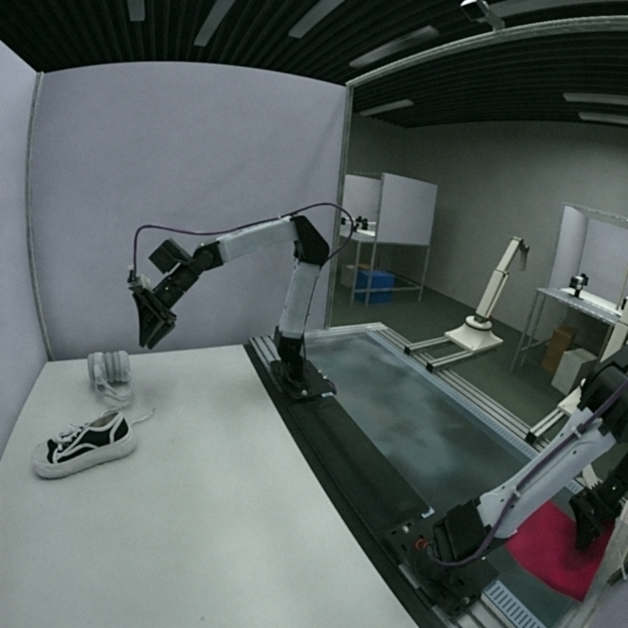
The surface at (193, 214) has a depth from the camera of 87.6 cm.
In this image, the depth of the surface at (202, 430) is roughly 64.7 cm.
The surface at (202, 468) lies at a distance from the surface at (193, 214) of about 70.7 cm.
